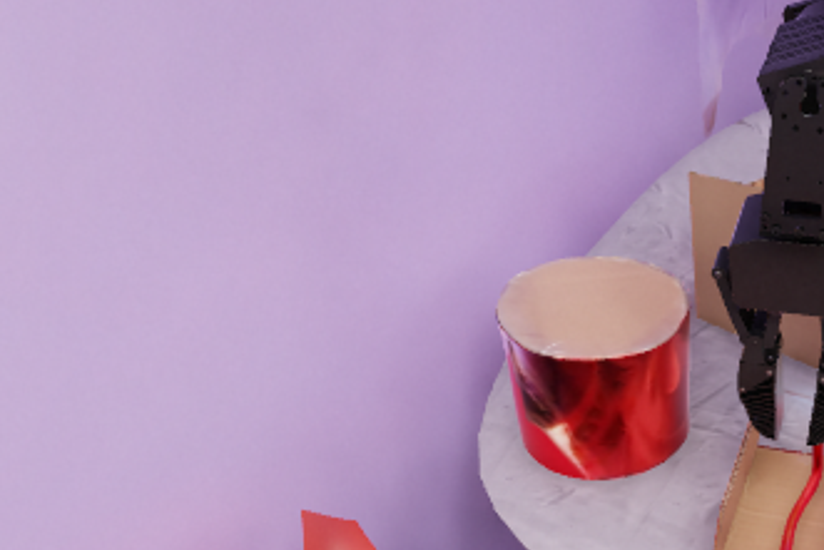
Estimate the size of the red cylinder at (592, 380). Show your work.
Actual size ≈ 17.2 cm
Edges: (592, 256), (592, 480)
Size in pixels = 480 - 256 = 224 px
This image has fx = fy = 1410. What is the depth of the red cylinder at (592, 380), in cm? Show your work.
Depth = focal length · actual size / size in pixels = 1410 · 17.2 / 224 = 108.3 cm
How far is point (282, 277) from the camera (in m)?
0.918
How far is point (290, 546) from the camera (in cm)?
101.3
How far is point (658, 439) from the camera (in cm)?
104.0
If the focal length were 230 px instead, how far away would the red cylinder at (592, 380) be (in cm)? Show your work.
Depth = focal length · actual size / size in pixels = 230 · 17.2 / 224 = 17.7 cm
